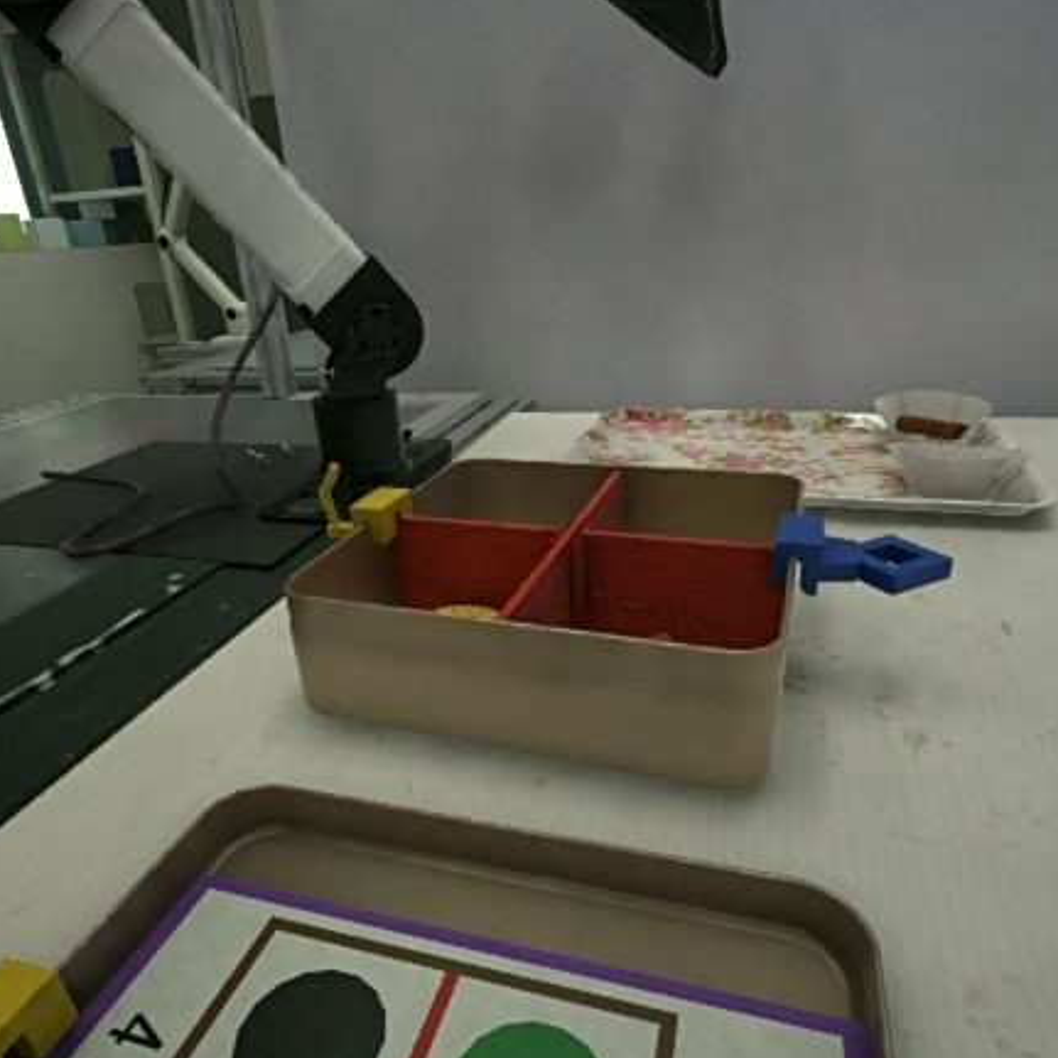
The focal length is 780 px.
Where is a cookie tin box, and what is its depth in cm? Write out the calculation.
Position in the image: (558, 713)
Opposite edges: (292, 634), (782, 676)
Size in pixels = sqrt((782 - 292)^2 + (676 - 634)^2) = 492 px
Actual size ≈ 17.5 cm
Depth = focal length * actual size / size in pixels = 780 * 17.5 / 492 = 27.7 cm
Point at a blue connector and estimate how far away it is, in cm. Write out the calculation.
Position in the image: (845, 556)
Opposite edges: (776, 552), (952, 567)
Size in pixels = sqrt((952 - 776)^2 + (567 - 552)^2) = 177 px
Actual size ≈ 6.3 cm
Depth = focal length * actual size / size in pixels = 780 * 6.3 / 177 = 27.8 cm
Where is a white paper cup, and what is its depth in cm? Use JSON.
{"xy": [963, 472], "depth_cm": 44.6}
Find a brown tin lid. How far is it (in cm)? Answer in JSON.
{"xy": [595, 892], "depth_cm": 22.3}
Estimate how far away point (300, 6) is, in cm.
75.3
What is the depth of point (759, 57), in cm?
64.8
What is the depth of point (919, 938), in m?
0.20
